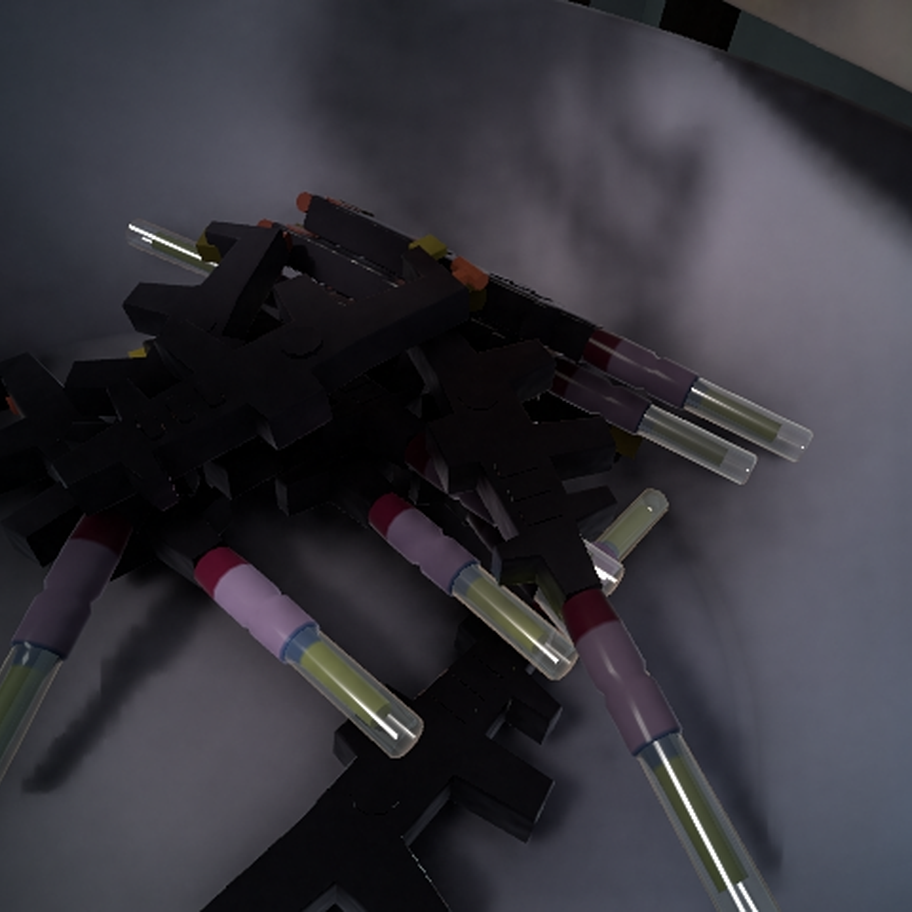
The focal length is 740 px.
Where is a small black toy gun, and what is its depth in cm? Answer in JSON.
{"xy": [242, 405], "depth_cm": 16.4}
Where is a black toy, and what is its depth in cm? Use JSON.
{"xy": [534, 510], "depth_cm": 16.1}
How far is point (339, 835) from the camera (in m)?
0.135
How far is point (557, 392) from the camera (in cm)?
21.7
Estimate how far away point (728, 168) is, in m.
0.217
